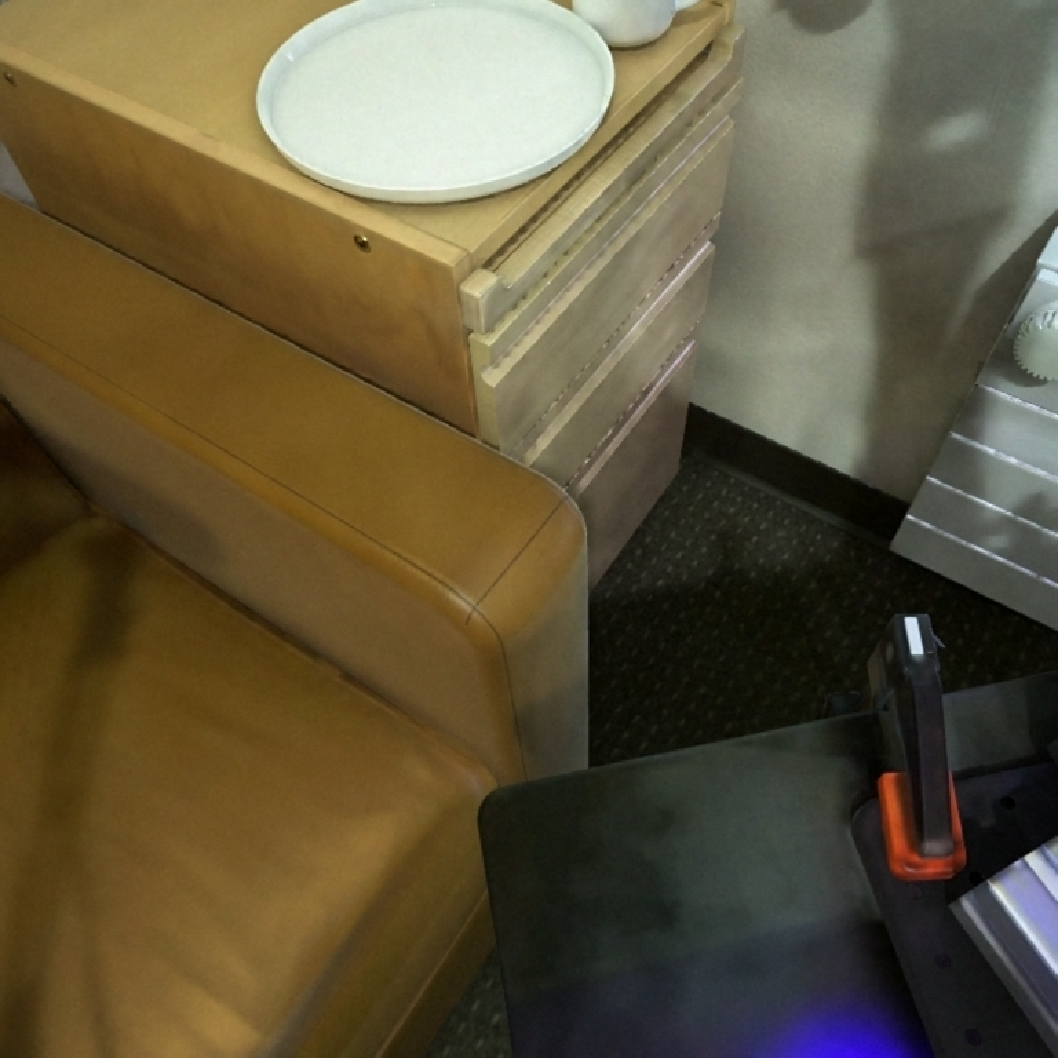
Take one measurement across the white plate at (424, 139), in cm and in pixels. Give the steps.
Real span ≈ 26.1 cm
Edges: (256, 101), (608, 101)
Apparent span = 608 - 256 = 352 px
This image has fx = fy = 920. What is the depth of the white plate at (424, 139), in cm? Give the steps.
Depth = focal length × real span / apparent span = 920 × 26.1 / 352 = 68.2 cm
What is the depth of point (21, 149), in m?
0.849
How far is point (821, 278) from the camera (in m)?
1.043
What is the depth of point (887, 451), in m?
1.171
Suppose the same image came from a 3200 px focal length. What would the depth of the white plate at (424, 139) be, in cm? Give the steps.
Depth = focal length × real span / apparent span = 3200 × 26.1 / 352 = 237.3 cm
